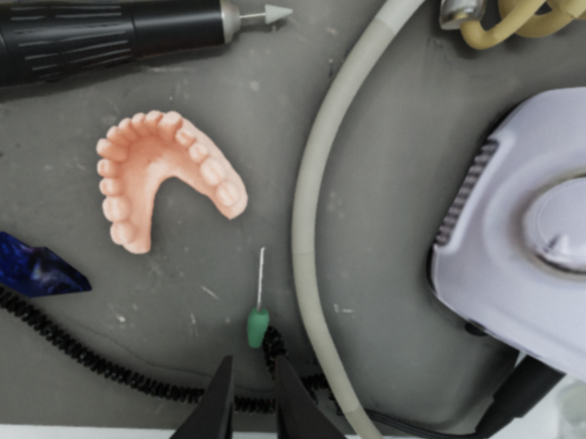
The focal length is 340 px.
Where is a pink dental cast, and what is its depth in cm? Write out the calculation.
Position in the image: (172, 154)
Opposite edges: (106, 196), (221, 151)
Size in the image = √((221 - 106)² + (196 - 151)²) = 123 px
Actual size ≈ 5.1 cm
Distance from the camera = focal length × actual size / size in the image = 340 × 5.1 / 123 = 14.1 cm
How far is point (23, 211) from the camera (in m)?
0.158
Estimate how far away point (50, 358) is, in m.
0.182
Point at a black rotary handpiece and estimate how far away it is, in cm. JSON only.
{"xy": [4, 51], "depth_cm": 11.6}
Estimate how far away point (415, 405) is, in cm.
19.4
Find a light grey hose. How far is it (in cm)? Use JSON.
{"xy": [321, 141], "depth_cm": 13.7}
